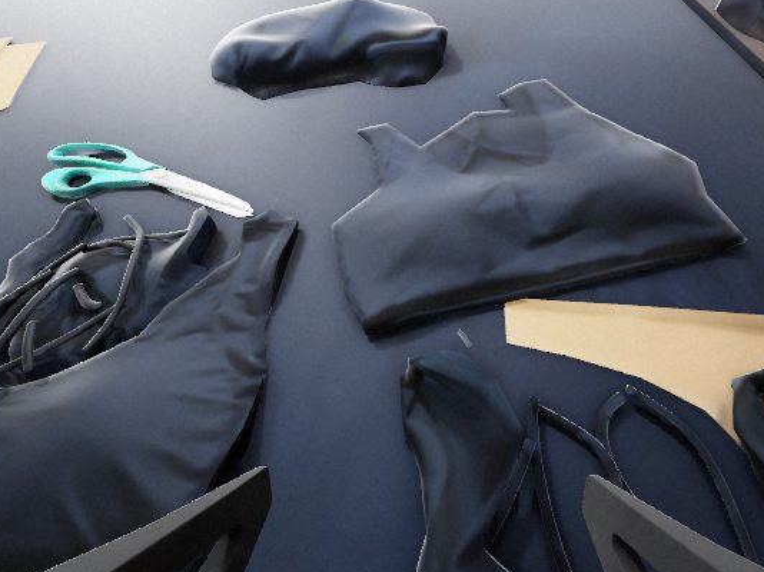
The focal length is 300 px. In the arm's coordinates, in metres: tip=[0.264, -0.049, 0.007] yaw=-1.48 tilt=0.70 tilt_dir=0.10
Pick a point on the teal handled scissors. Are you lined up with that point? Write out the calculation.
Teal handled scissors: pixel (83, 168)
Where the gripper would land if it went straight down: (427, 475)
Gap right in the image ≈ -0.349 m
Gap up in the image ≈ 0.261 m
Image right, in the arm's axes = (cos(yaw), sin(yaw)) = (cos(-1.48), sin(-1.48)) = (0.091, -0.996)
Image up, in the arm's axes = (-sin(yaw), cos(yaw)) = (0.996, 0.091)
Move = gap right × image right + gap up × image up = -0.349 × (0.091, -0.996) + 0.261 × (0.996, 0.091) = (0.228, 0.371) m
Goal = tip + move = (0.264, -0.049) + (0.228, 0.371) = (0.492, 0.322) m
Distance to move = √(0.228² + 0.371²) = 0.435 m
Lined up (within 0.02 m)? 0.435 ≥ 0.02, so no
